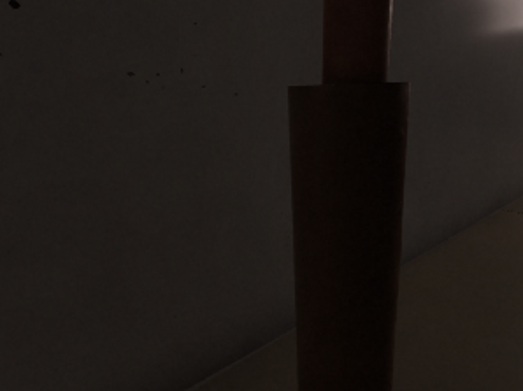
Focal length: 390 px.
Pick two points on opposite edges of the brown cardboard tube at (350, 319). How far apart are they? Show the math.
Real size ≈ 4.7 cm
Endpoints: (295, 319), (396, 319)
Apparent size = 396 - 295 = 101 px
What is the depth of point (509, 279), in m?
0.561
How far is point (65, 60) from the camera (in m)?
0.246
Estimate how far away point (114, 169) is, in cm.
28.0
